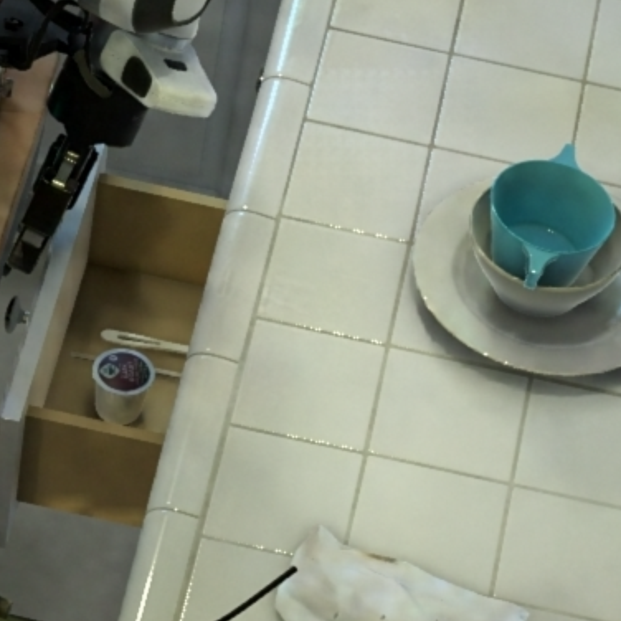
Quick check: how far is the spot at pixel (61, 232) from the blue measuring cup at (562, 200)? 0.40 m.
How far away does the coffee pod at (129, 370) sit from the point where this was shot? 3.07 m.
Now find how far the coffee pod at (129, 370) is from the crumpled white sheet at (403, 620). 0.45 m.
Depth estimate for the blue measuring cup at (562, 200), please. 2.96 m.
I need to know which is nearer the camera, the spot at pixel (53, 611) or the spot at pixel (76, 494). The spot at pixel (76, 494).
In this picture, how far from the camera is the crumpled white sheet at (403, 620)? 2.71 m.
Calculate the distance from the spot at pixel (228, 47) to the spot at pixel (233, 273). 1.01 m.
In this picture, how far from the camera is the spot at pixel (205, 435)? 2.84 m.
